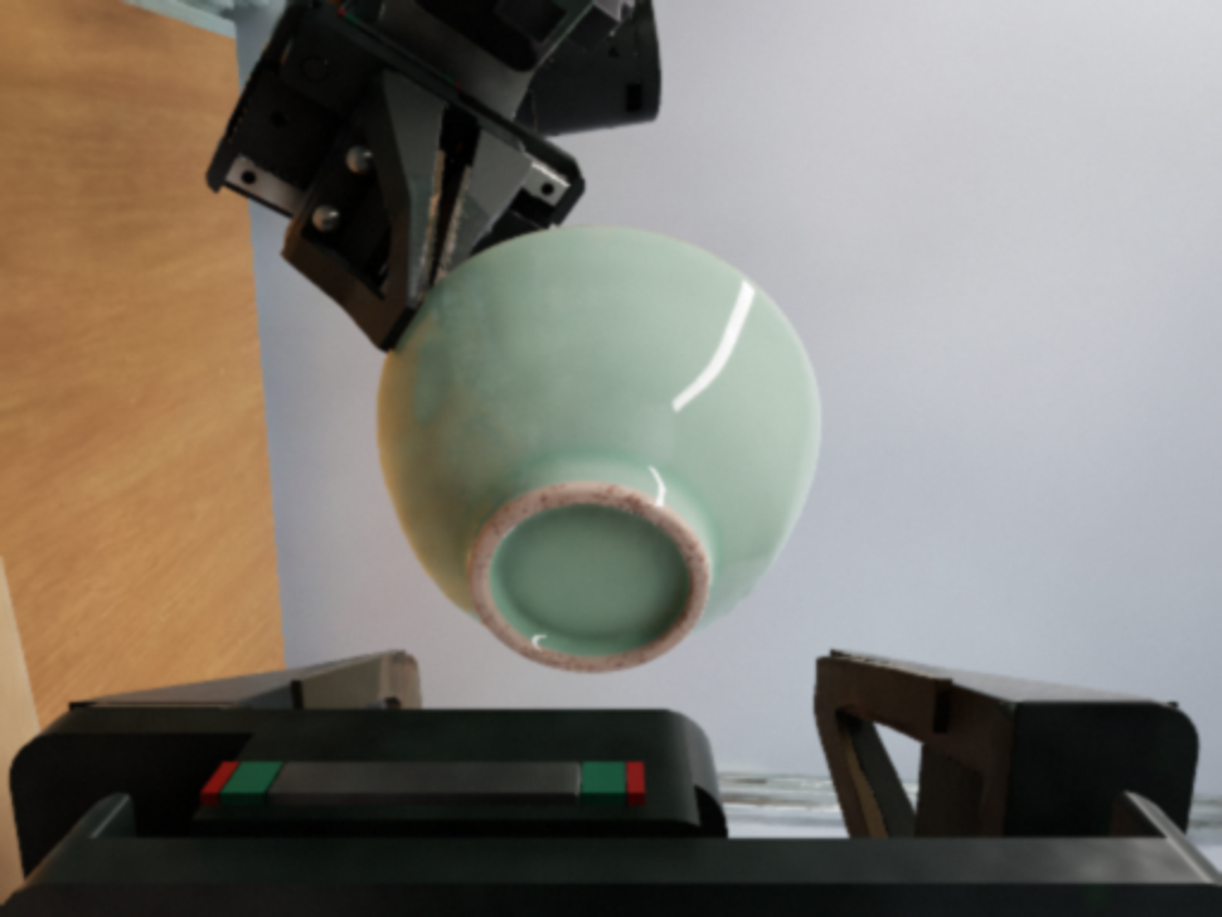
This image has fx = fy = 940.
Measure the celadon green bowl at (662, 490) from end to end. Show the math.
Actual size ≈ 10.3 cm
Opposite edges: (460, 608), (729, 262)
Size in the image = √((729 − 460)² + (608 − 262)²) = 438 px
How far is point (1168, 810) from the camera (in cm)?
10.2
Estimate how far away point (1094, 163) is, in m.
0.793
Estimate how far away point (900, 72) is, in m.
0.779
